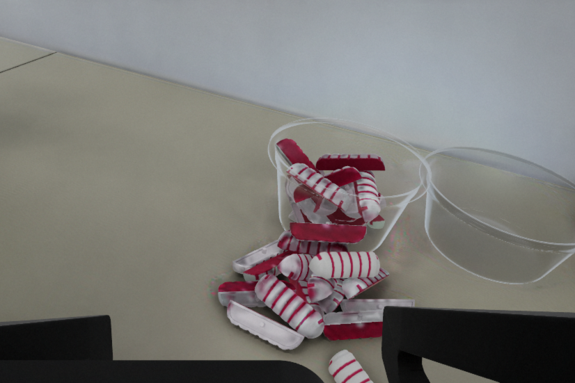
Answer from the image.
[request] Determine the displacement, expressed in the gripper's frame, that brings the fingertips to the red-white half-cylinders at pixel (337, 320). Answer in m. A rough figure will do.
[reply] The hand-frame displacement from the fingertips to the red-white half-cylinders at pixel (337, 320) is 0.05 m to the right, 0.07 m down and 0.17 m forward.
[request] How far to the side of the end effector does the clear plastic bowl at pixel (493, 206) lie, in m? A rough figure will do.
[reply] Just about 0.22 m to the right.
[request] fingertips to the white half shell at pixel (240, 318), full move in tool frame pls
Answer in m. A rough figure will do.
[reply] Go 0.01 m to the left, 0.07 m down and 0.17 m forward.
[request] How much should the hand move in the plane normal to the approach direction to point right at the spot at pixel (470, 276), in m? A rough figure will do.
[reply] Aligning the claw with the spot at pixel (470, 276) in the gripper's frame takes 0.17 m to the right and 0.07 m down.
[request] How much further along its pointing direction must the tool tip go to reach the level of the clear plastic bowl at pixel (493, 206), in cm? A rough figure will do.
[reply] Close to 33 cm.
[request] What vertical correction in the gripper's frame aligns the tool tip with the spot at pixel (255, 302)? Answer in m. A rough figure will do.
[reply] For the arm to point straight at the spot at pixel (255, 302), its up/down shift in the end effector's frame is 0.07 m down.
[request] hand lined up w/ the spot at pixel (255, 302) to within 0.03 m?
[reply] No.
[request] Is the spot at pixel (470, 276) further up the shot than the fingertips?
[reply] Yes.
